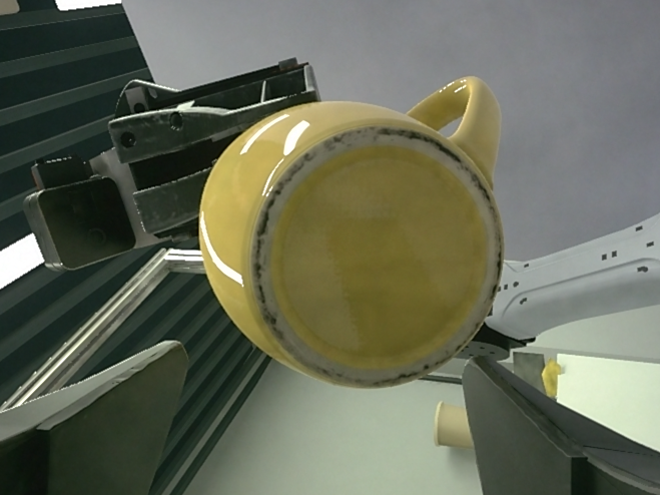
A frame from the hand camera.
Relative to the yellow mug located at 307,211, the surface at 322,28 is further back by 0.588 m.
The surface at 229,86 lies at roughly 0.244 m from the camera.
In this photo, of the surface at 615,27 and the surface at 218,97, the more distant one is the surface at 615,27.
